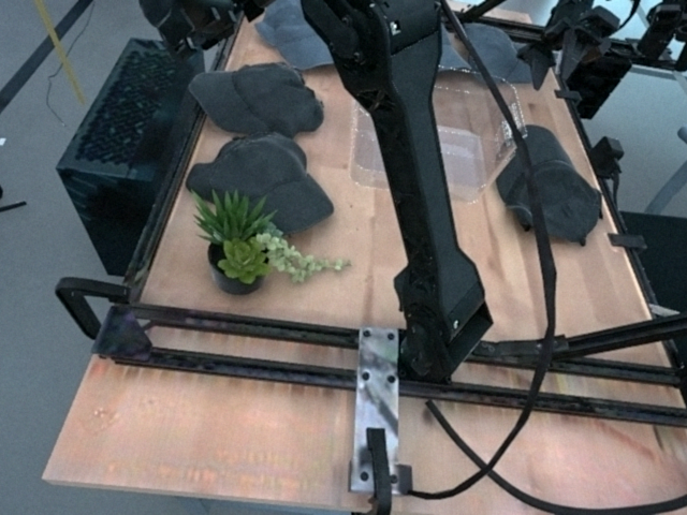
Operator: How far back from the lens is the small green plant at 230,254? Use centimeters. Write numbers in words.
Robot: Fifty-three centimetres
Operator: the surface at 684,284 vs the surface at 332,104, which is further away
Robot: The surface at 684,284
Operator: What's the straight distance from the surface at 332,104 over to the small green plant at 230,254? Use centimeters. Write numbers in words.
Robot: Forty-five centimetres
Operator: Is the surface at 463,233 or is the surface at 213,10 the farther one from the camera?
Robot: The surface at 463,233
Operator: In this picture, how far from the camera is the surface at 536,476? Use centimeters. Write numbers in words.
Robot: Fifty-two centimetres
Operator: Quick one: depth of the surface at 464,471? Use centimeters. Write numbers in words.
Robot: Fifty-one centimetres
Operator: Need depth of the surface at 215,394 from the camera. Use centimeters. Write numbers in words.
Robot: Fifty-one centimetres
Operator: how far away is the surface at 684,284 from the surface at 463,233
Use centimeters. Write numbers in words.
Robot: Eighty-five centimetres
